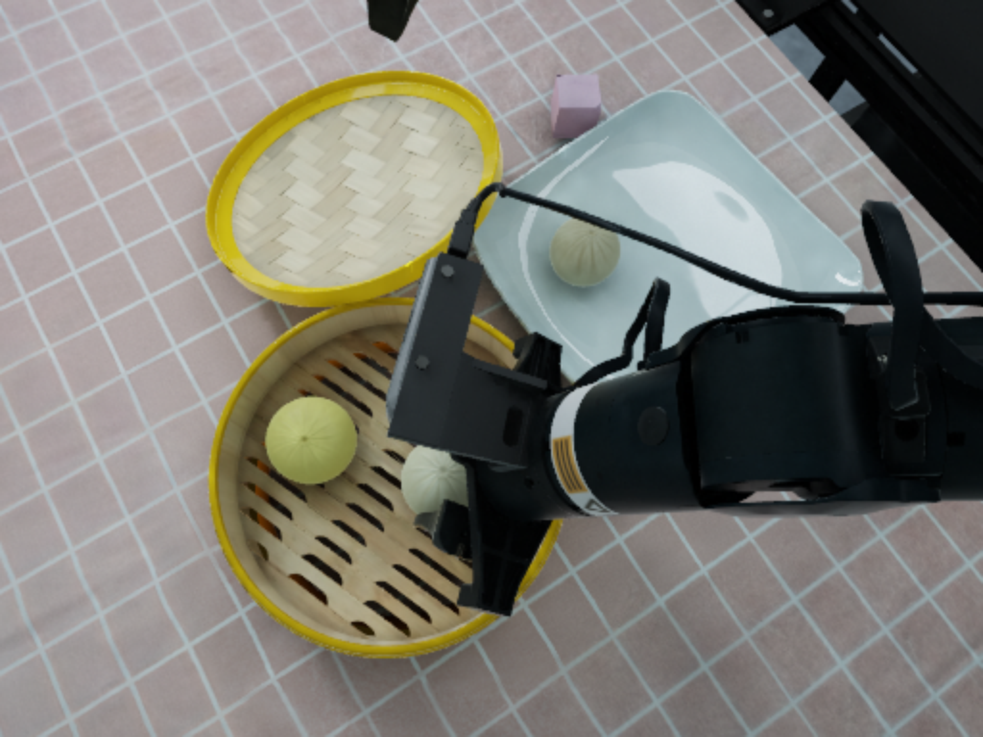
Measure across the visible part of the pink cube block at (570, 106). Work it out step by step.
Physical span ≈ 4.1 cm
Edges: (551, 106), (600, 106)
Apparent span = 600 − 551 = 49 px
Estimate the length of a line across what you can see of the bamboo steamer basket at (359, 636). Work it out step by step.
Physical span ≈ 21.0 cm
Edges: (291, 328), (378, 657)
Apparent span = √((378 − 291)² + (657 − 328)²) = 340 px
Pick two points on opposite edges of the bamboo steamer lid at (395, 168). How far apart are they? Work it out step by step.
Physical span ≈ 22.3 cm
Edges: (219, 257), (493, 119)
Apparent span = √((493 − 219)² + (257 − 119)²) = 307 px
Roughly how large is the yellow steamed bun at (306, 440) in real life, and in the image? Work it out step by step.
Physical span ≈ 5.6 cm
Edges: (264, 440), (356, 440)
Apparent span = 356 − 264 = 92 px
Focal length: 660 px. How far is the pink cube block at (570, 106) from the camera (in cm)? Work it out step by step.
Distance from the camera = focal length × physical span / apparent span = 660 × 4.1 / 49 = 55.2 cm
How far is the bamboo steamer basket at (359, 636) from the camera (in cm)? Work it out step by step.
Distance from the camera = focal length × physical span / apparent span = 660 × 21.0 / 340 = 40.8 cm
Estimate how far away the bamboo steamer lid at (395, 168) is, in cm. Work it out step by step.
Distance from the camera = focal length × physical span / apparent span = 660 × 22.3 / 307 = 47.9 cm
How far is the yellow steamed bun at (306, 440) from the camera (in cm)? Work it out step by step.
Distance from the camera = focal length × physical span / apparent span = 660 × 5.6 / 92 = 40.2 cm
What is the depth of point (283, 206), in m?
0.50
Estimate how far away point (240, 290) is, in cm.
50.1
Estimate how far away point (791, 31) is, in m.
1.55
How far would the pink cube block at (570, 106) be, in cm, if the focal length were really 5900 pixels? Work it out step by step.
Distance from the camera = focal length × physical span / apparent span = 5900 × 4.1 / 49 = 493.7 cm
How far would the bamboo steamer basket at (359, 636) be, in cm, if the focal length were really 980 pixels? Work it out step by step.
Distance from the camera = focal length × physical span / apparent span = 980 × 21.0 / 340 = 60.5 cm
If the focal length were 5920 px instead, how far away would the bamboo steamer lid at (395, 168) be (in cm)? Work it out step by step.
Distance from the camera = focal length × physical span / apparent span = 5920 × 22.3 / 307 = 430.0 cm
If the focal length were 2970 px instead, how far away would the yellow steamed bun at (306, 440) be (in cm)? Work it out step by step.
Distance from the camera = focal length × physical span / apparent span = 2970 × 5.6 / 92 = 180.8 cm
